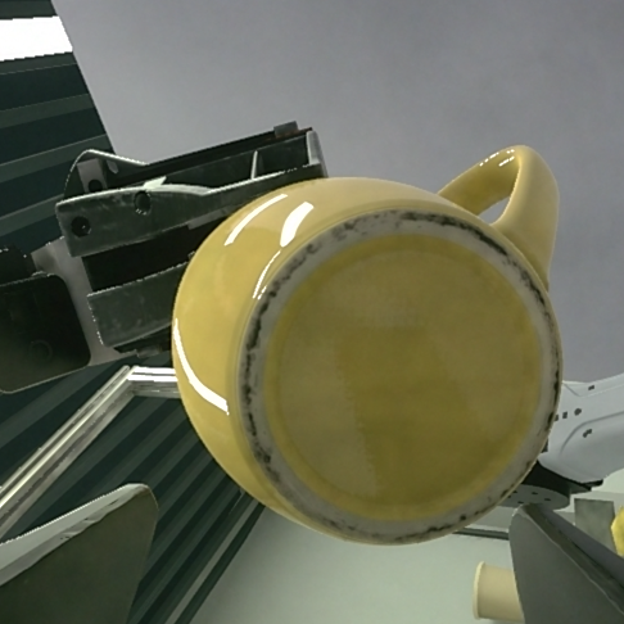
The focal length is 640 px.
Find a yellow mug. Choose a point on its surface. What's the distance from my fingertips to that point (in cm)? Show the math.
Where the fingertips would meet: pixel (331, 486), depth ≈ 14.2 cm
Yellow mug: pixel (311, 319), depth ≈ 10.2 cm
Forward = object depth - fingertip depth = 10.2 - 14.2 = -4.0 cm
Right of the fingertips ≈ -0.3 cm
Down from the fingertips ≈ -3.4 cm
Total distance = √(forward² + right² + down²) = √((-4.0)² + (-0.3)² + (-3.4)²) = 5.3 cm
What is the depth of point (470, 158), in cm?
67.2
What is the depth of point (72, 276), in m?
0.269
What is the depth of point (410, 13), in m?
0.615
